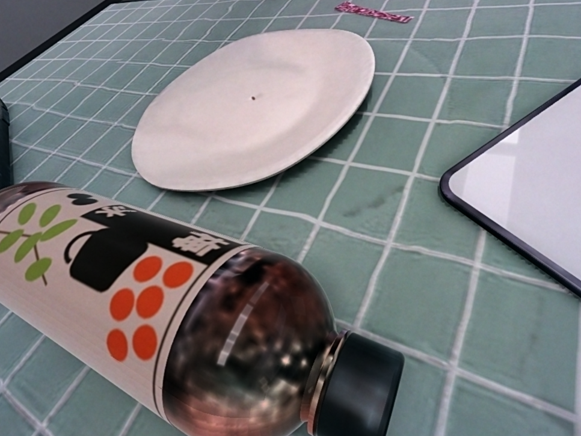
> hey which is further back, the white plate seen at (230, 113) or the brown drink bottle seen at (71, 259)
white plate
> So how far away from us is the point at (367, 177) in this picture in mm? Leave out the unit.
179
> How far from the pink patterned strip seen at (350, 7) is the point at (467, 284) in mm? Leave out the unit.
295
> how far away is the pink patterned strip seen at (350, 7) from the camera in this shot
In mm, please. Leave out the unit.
308
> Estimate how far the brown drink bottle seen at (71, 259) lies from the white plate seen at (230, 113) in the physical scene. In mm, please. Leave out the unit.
175
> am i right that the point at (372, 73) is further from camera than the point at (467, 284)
Yes.
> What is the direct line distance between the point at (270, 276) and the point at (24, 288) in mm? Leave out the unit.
93
